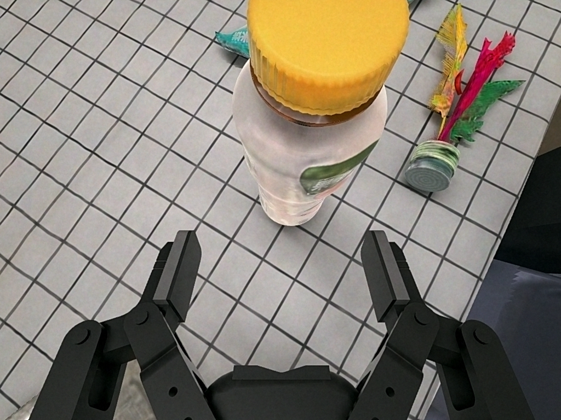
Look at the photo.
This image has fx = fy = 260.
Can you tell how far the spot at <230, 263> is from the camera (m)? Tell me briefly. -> Estimated at 0.264m.
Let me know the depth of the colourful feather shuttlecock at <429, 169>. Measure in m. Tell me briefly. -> Looks like 0.232m.
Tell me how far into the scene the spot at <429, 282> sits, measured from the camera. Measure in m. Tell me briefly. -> Looks like 0.253m.
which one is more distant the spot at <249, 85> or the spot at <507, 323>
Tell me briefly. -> The spot at <507, 323> is further away.
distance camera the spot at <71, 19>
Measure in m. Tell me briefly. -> Roughly 0.334m from the viewpoint.
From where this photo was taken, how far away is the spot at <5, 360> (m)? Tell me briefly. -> That's 0.255m.
